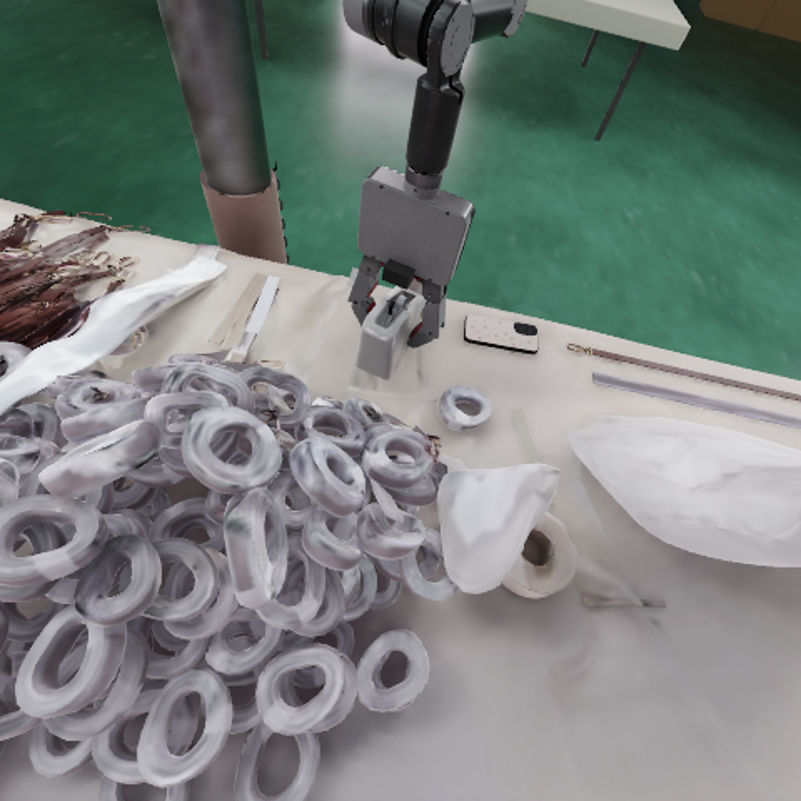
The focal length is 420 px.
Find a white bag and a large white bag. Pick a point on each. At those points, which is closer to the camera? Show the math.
White bag: pixel (473, 561), depth ≈ 47.4 cm
Large white bag: pixel (710, 481), depth ≈ 57.4 cm
Comparison: 47.4 < 57.4
Closer: white bag
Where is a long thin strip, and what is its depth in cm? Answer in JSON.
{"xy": [771, 414], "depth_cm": 88.2}
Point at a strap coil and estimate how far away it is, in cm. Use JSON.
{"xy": [231, 421], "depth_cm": 44.9}
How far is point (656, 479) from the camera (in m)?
0.609
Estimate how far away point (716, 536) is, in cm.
53.0
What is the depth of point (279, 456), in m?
0.458
